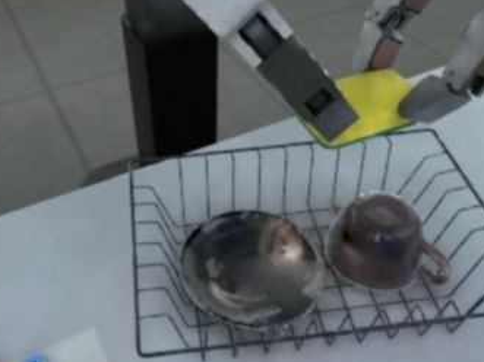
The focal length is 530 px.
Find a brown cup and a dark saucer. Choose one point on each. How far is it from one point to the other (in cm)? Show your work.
Brown cup: pixel (356, 247), depth ≈ 55.1 cm
Dark saucer: pixel (247, 262), depth ≈ 59.5 cm
Offset in the image plane ≈ 11.0 cm
Depth offset = 59.5 − 55.1 = 4.4 cm
Total distance = √(offset in the image plane² + depth offset²) = √(11.0² + 4.4²) = 11.8 cm
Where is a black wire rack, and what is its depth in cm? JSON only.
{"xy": [135, 269], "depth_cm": 50.6}
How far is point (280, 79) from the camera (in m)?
0.383
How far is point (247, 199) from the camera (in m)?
0.682
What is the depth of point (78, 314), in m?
0.567
